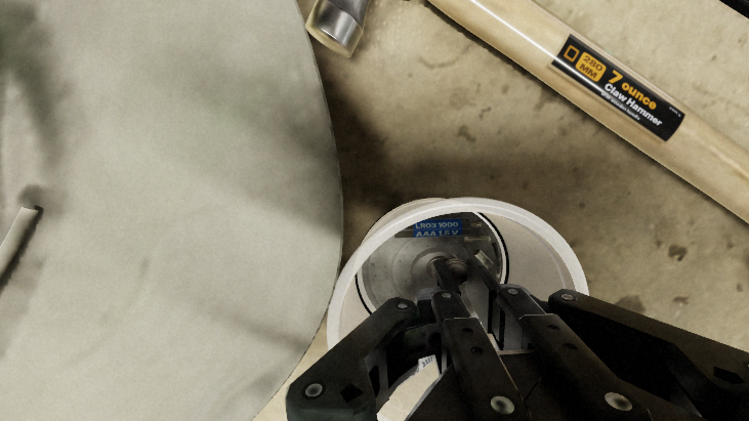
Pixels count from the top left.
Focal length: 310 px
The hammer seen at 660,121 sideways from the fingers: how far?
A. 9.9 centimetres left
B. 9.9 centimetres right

B. 9.9 centimetres right

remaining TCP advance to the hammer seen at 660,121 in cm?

0.7 centimetres

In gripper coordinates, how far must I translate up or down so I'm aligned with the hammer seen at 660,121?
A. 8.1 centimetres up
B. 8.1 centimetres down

A. 8.1 centimetres up

